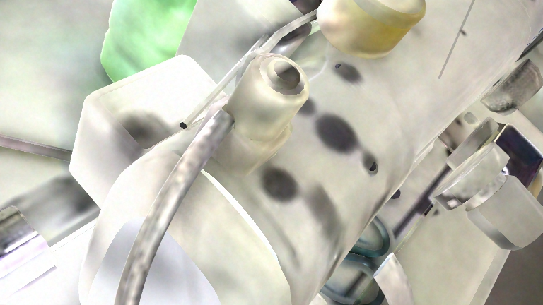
Tell me the distance between the camera and the teal handled scissors at (351, 255). Report lengths in m. A rough figure will do. -> 0.43 m.
camera-to-pixel (20, 277) minus camera-to-pixel (205, 92)? Report lengths in m. A rough figure will do. -> 0.10 m.
How far does the camera sit from the cream hollow cylinder at (286, 87)? Report lengths in m. A rough figure will do. -> 0.13 m.
What depth does the camera see pixel (427, 153) at? Report lengths in m. A rough figure will do. -> 0.56 m.
